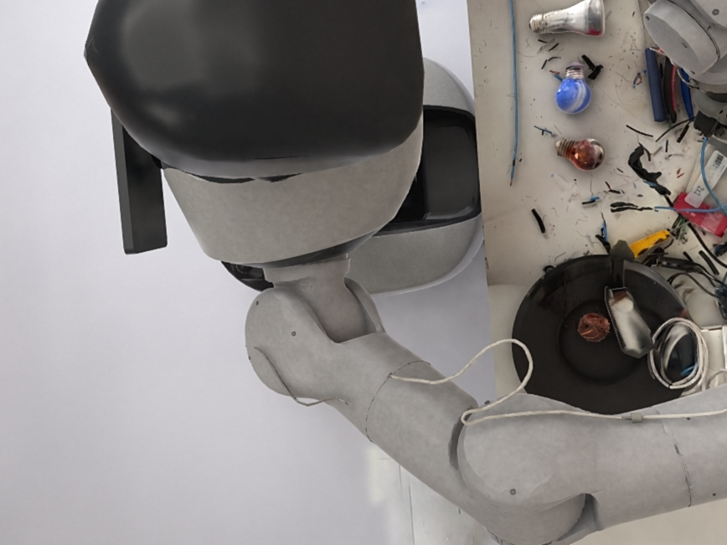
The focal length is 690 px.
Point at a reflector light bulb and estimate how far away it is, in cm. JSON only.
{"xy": [574, 17], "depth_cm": 94.8}
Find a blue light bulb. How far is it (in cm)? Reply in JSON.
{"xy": [572, 92], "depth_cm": 94.6}
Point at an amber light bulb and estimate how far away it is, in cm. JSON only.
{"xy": [593, 158], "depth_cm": 94.2}
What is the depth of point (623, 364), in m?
0.97
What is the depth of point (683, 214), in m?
0.95
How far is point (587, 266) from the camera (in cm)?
94.3
